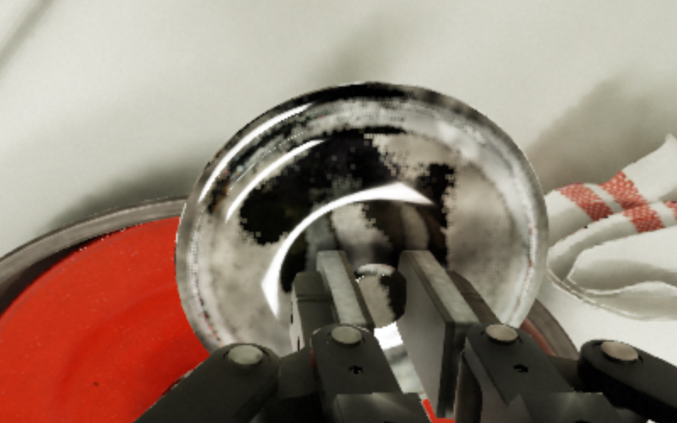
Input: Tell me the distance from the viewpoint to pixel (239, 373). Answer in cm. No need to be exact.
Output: ~11cm
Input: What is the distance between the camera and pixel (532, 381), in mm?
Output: ~116mm
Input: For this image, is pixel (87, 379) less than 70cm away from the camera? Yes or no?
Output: yes
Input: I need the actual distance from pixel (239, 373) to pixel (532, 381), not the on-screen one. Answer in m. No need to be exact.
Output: ~0.05m
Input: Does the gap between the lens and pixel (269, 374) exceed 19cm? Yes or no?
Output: no
